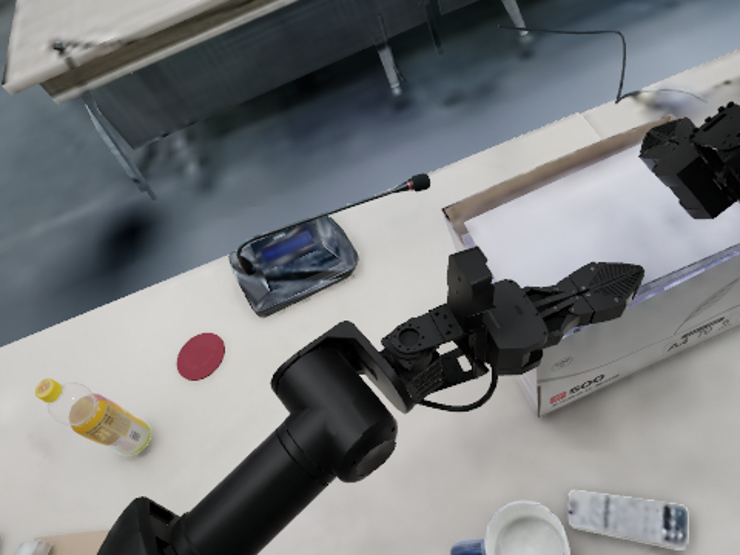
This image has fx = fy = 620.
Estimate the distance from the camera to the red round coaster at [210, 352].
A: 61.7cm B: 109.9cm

B

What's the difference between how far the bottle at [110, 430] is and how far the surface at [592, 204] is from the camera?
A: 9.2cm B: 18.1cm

B

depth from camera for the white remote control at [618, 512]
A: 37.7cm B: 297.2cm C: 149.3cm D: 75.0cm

D

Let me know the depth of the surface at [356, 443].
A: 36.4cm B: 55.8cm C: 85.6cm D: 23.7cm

B

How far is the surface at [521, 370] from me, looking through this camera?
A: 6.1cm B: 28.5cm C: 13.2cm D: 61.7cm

D

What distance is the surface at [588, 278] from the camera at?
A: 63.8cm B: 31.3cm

A

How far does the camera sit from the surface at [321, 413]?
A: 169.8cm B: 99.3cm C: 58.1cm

C

